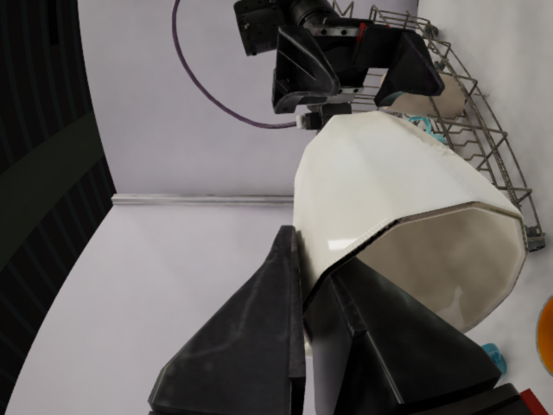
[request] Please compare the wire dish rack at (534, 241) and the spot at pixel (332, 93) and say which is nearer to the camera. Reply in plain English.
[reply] Going with the spot at pixel (332, 93).
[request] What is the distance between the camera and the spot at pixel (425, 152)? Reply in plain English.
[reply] Around 7.8 centimetres.
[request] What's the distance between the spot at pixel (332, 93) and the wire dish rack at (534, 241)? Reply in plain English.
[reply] My estimate is 30.9 centimetres.
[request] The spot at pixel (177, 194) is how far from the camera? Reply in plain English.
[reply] It's roughly 91.9 centimetres from the lens.
